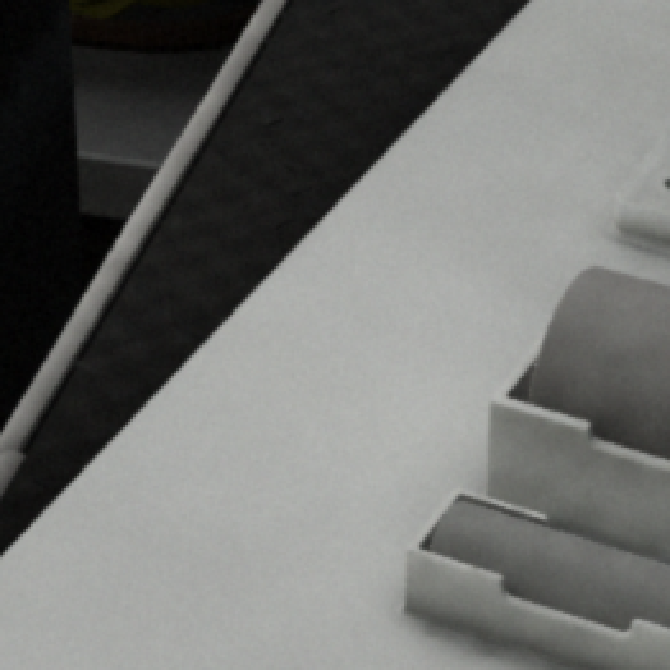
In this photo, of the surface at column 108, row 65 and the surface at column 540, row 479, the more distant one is the surface at column 108, row 65.
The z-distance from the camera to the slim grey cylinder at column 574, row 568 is 49.3 centimetres.
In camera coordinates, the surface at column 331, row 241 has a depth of 59.3 centimetres.
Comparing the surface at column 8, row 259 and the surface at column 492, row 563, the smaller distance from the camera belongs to the surface at column 492, row 563.
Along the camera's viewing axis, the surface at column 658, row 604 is 48.7 centimetres out.
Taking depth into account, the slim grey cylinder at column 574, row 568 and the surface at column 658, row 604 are 1.5 centimetres apart.
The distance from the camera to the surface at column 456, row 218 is 59.9 centimetres.
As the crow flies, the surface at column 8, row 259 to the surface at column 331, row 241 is 23.0 centimetres.
